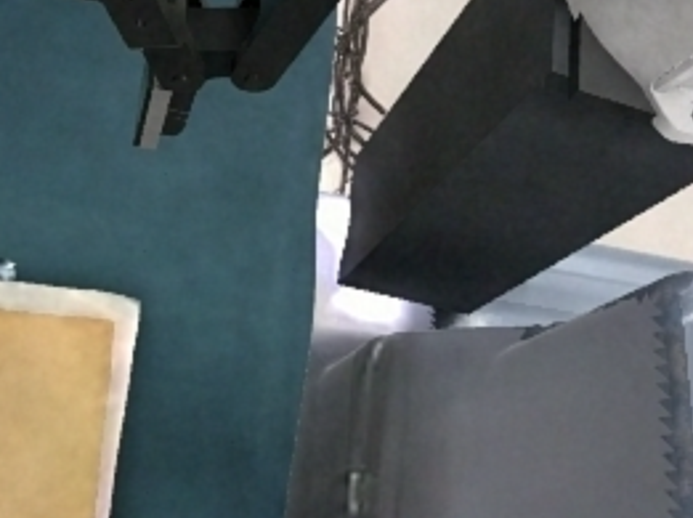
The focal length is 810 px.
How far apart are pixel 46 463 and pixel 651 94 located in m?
0.340

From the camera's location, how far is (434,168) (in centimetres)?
57.7

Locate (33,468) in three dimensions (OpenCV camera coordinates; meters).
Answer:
(-0.107, 0.072, 0.279)

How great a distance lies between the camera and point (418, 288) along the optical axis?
758 mm

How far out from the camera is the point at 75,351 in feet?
0.969

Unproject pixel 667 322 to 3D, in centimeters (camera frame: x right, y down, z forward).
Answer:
(15.1, 3.0, 37.9)

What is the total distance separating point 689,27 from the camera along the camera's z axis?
39.3 centimetres

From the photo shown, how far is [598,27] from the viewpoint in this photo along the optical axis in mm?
427

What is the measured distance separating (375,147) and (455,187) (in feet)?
0.674

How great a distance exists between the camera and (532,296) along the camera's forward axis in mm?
843

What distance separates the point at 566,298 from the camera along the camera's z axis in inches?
33.60

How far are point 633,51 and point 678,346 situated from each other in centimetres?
15.7

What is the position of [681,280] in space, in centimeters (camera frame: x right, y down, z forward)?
(16.1, 1.0, 38.8)

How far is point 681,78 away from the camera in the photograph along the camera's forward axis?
1.349ft

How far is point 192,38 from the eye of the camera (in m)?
0.200
